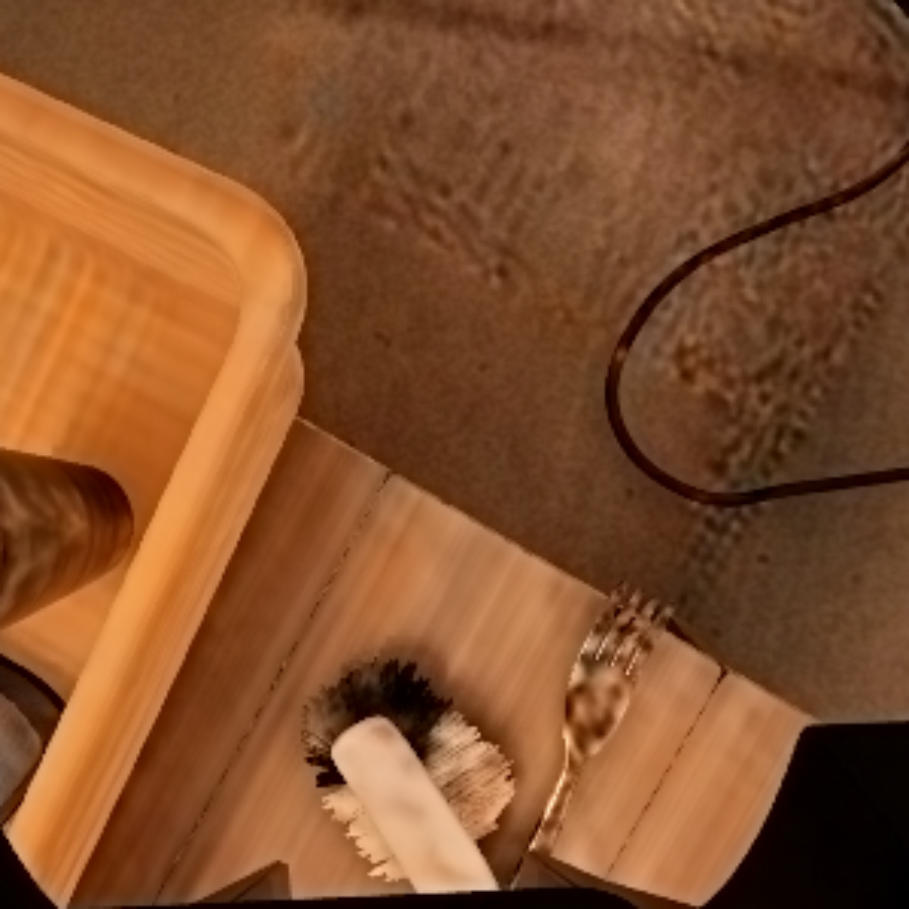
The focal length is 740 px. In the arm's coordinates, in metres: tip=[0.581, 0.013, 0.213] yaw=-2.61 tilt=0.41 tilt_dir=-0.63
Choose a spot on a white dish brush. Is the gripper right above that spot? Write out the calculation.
White dish brush: at (430, 770)
Where the gripper would land: (471, 655)
Offset right in the image ≈ -0.014 m
Offset up in the image ≈ -0.036 m
Image right, in the arm's axes = (cos(yaw), sin(yaw)) = (cos(-2.61), sin(-2.61)) = (-0.862, -0.507)
Image up, in the arm's axes = (-sin(yaw), cos(yaw)) = (0.507, -0.862)
Move = offset right * image right + offset up * image up = -0.014 * (-0.862, -0.507) + (-0.036) * (0.507, -0.862) = (-0.006, 0.038) m
Target = tip + move = (0.581, 0.013) + (-0.006, 0.038) = (0.575, 0.051) m
Length of the move = sqrt((-0.006)^2 + 0.038^2) = 0.038 m
Lined up (within 0.02 m)? 0.038 >= 0.02, so no
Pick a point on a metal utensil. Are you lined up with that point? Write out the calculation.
Metal utensil: at (588, 694)
Where the gripper would land: (471, 655)
Offset right in the image ≈ 0.047 m
Offset up in the image ≈ -0.013 m
Image right, in the arm's axes = (cos(yaw), sin(yaw)) = (cos(-2.61), sin(-2.61)) = (-0.862, -0.507)
Image up, in the arm's axes = (-sin(yaw), cos(yaw)) = (0.507, -0.862)
Move = offset right * image right + offset up * image up = 0.047 * (-0.862, -0.507) + (-0.013) * (0.507, -0.862) = (-0.047, -0.013) m
Target = tip + move = (0.581, 0.013) + (-0.047, -0.013) = (0.534, 0.000) m
Length of the move = sqrt((-0.047)^2 + (-0.013)^2) = 0.049 m
Lined up (within 0.02 m)? 0.049 >= 0.02, so no
